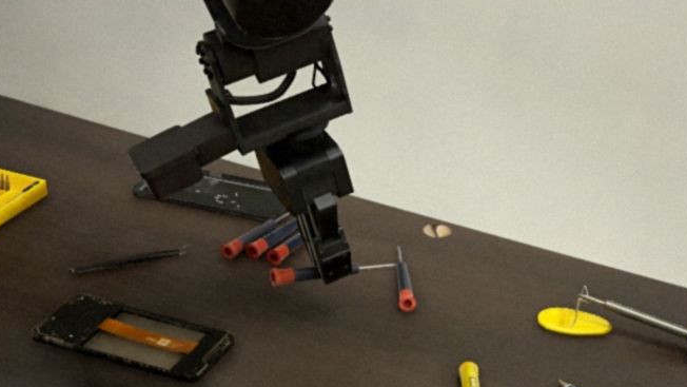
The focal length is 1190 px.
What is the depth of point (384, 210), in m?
1.267
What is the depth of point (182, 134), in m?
0.924
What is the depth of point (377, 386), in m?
1.004
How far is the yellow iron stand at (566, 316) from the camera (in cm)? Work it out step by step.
Real span ≈ 5.8 cm
Endpoints: (538, 316), (599, 316)
Apparent span = 599 − 538 = 61 px
Depth = focal length × real span / apparent span = 1190 × 5.8 / 61 = 113.1 cm
